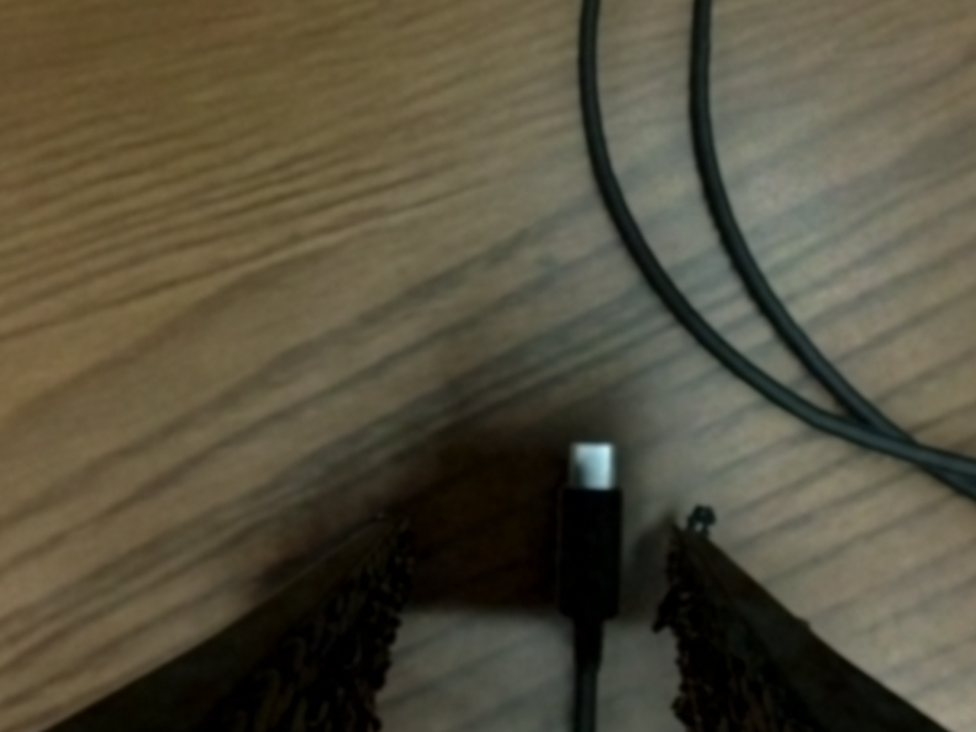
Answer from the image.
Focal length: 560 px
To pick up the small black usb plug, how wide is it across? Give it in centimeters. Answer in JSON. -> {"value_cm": 1.2}
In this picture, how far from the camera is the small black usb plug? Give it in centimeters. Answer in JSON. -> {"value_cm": 10.0}
